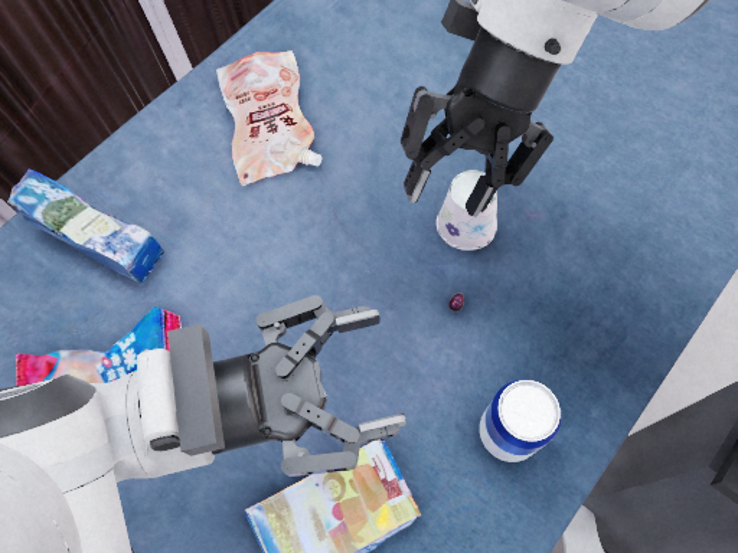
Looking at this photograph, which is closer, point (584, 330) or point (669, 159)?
point (584, 330)

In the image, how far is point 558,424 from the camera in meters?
0.58

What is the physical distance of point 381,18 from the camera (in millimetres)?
922

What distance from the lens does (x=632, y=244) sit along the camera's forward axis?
2.504 feet

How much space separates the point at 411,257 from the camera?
0.77 metres

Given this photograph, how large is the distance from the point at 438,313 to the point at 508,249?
0.387 ft

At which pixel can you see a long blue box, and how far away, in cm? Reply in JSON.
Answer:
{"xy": [68, 212], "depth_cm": 75.2}

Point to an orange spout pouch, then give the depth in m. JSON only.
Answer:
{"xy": [283, 133], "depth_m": 0.828}

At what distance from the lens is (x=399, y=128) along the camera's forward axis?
844mm

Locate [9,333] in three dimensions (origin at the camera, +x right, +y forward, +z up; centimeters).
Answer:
(-42.4, 75.1, -6.7)

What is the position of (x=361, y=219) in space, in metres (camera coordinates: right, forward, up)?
(-0.010, 0.792, 0.071)

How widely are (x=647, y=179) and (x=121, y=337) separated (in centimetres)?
66.9

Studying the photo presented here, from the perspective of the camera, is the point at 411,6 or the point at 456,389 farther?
the point at 411,6

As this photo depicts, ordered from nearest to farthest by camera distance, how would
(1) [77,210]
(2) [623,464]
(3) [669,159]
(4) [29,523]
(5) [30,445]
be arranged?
(4) [29,523], (5) [30,445], (1) [77,210], (3) [669,159], (2) [623,464]

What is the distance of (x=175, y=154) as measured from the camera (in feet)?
2.76

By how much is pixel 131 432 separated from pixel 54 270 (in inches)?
15.13

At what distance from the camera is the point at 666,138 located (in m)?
0.82

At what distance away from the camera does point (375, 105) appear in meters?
0.86

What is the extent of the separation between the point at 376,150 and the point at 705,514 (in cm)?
60.6
